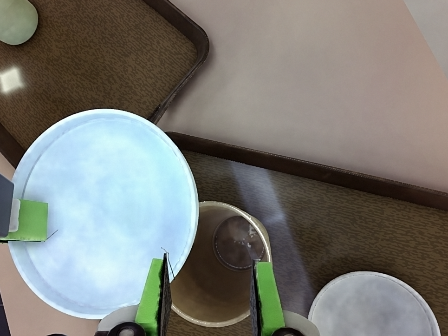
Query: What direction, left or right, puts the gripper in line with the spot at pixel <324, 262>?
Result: Horizontally, the spot at pixel <324, 262> is offset from the gripper to the right.
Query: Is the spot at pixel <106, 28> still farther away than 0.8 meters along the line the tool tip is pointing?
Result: No
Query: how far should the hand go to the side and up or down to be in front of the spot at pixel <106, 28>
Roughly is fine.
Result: The in-plane displacement between the gripper axis and the spot at pixel <106, 28> amounts to 0.15 meters to the left and 0.11 meters up.
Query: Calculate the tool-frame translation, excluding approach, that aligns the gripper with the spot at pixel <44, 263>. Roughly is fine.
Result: To center the spot at pixel <44, 263> on the tool axis, the gripper moves 0.10 meters to the left and 0.03 meters down.
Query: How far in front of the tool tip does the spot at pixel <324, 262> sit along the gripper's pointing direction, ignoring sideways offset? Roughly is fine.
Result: For the fingertips to be even with the spot at pixel <324, 262>, the arm must advance 0.21 meters.
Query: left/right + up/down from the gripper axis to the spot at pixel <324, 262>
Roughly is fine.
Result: Aligning the claw with the spot at pixel <324, 262> in the end effector's frame takes 0.12 meters to the right and 0.13 meters down.
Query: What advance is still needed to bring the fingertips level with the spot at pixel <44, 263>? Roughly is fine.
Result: Projected onto the approach axis, the distance from the fingertips to the spot at pixel <44, 263> comes to 0.05 meters.
